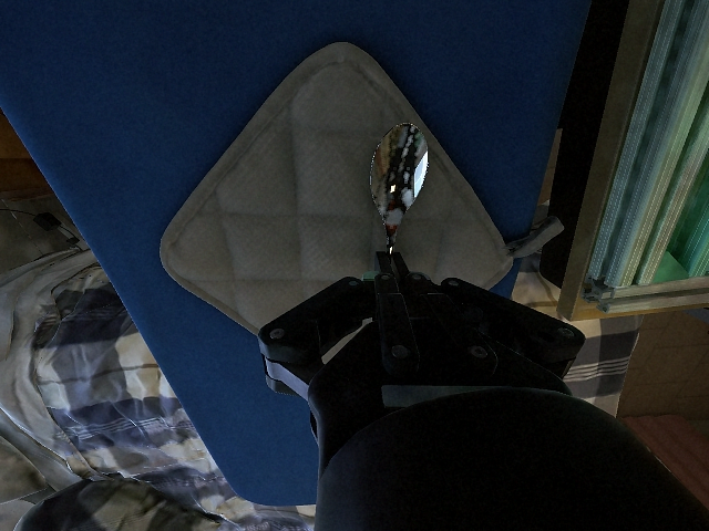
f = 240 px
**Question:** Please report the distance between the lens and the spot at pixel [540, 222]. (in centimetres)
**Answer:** The camera is 69.9 cm from the spot at pixel [540, 222].

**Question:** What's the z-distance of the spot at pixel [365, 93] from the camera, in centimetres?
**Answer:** It's about 13.6 cm away.

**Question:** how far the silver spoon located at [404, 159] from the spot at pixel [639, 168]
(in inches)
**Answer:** They're about 10.6 in apart.

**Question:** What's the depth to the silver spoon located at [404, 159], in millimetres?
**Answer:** Estimated at 139 mm.

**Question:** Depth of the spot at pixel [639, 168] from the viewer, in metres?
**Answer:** Estimated at 0.233 m.

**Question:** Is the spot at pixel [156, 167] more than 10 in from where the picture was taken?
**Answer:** No

